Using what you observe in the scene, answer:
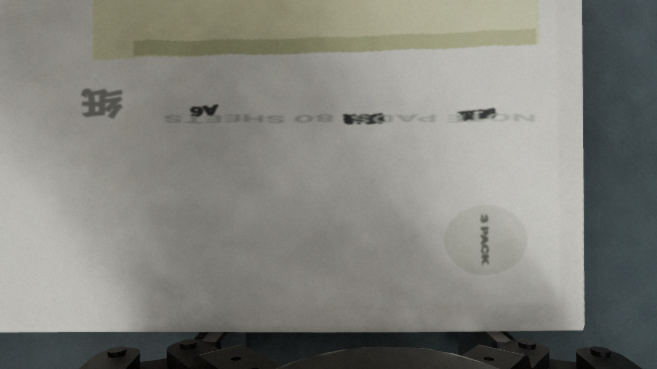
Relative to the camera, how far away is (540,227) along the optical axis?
5.66 inches

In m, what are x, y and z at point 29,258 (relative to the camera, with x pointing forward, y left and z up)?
(0.145, 0.101, -0.025)

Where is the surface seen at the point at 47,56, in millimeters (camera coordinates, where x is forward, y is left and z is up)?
(148, 96, 44)

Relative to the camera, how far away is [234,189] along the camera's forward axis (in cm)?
14.5

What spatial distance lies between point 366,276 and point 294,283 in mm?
25

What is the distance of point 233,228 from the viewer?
5.69 inches

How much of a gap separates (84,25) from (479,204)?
0.486 feet

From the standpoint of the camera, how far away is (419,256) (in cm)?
14.4

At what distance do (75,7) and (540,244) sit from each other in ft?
0.58

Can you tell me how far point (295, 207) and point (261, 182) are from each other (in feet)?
0.05

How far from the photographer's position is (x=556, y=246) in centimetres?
14.3

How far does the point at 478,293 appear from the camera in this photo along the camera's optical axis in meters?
0.14

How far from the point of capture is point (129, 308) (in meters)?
0.14

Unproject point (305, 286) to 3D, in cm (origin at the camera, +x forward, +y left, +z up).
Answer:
(14.3, 0.8, -3.5)

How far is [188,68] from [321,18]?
0.05 meters

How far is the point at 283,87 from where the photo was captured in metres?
0.15

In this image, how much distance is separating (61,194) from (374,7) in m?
0.12

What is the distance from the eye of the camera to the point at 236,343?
154 mm
